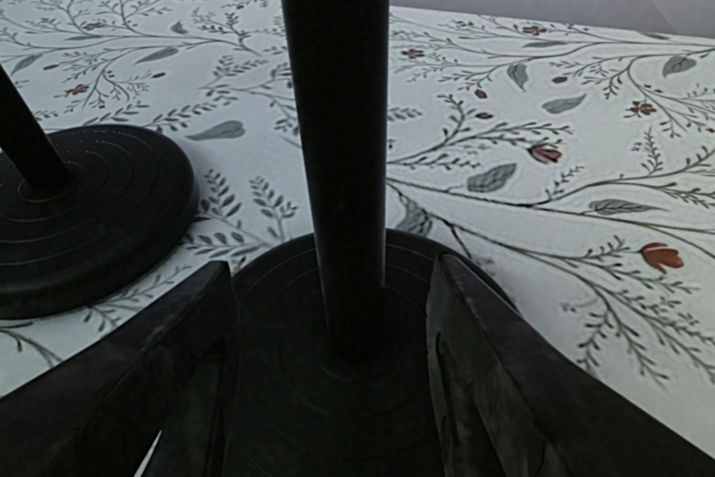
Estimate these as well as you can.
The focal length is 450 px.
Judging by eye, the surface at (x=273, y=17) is 36.2 centimeters from the camera.
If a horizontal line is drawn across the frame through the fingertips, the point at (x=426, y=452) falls below it.
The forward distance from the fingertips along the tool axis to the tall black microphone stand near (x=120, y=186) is 10.3 centimeters.
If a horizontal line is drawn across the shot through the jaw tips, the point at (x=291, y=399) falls below it.
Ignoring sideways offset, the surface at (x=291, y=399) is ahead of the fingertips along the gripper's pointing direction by 0.8 centimeters.
